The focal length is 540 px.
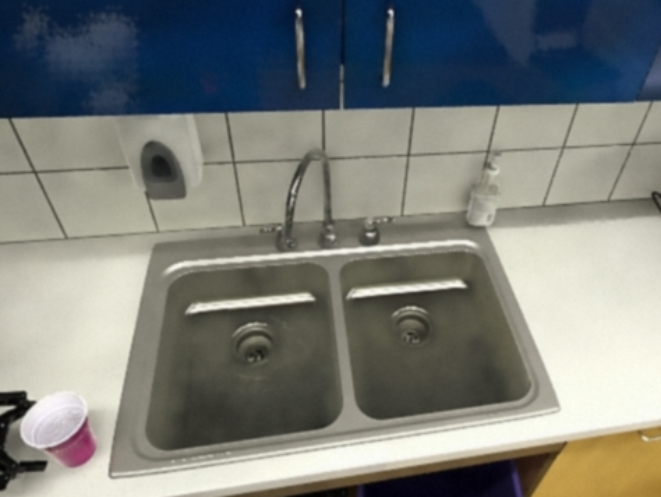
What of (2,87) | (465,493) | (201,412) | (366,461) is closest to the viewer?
(2,87)

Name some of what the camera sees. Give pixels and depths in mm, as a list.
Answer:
- plastic cup (60, 412): 992 mm

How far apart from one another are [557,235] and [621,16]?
785 mm

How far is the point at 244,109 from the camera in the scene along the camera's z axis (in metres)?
0.73

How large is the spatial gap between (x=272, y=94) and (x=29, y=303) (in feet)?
2.71

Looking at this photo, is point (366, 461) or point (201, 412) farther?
point (201, 412)

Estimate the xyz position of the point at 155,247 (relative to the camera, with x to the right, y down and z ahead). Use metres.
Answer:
(-0.404, -0.006, 1.345)

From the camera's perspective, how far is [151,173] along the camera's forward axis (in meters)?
1.12

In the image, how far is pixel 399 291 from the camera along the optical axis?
139.7 centimetres

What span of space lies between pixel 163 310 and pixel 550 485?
1006 millimetres

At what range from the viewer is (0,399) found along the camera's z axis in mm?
972

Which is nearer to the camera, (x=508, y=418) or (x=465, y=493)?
(x=508, y=418)

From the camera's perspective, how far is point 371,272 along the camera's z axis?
1.36m

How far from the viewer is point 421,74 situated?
709 mm

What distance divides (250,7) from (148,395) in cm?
76.3

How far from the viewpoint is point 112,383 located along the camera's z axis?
1.11 meters

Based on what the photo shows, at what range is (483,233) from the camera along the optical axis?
1362 millimetres

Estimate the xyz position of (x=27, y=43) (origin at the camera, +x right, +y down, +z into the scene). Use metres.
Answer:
(-0.339, -0.234, 0.650)
